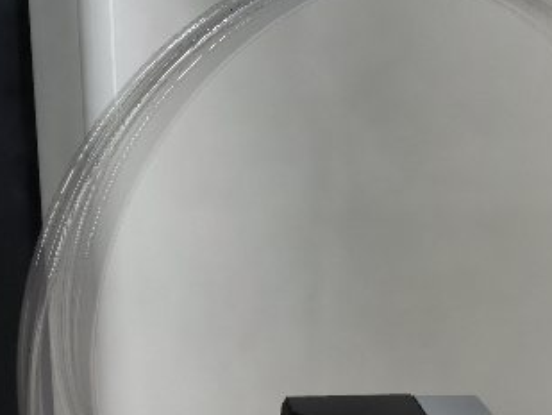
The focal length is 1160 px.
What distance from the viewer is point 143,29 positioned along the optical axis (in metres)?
0.143

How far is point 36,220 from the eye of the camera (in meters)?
0.197

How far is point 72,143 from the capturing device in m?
0.154

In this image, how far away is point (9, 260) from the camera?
196mm

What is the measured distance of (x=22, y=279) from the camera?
198 millimetres

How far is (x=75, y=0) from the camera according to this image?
144mm
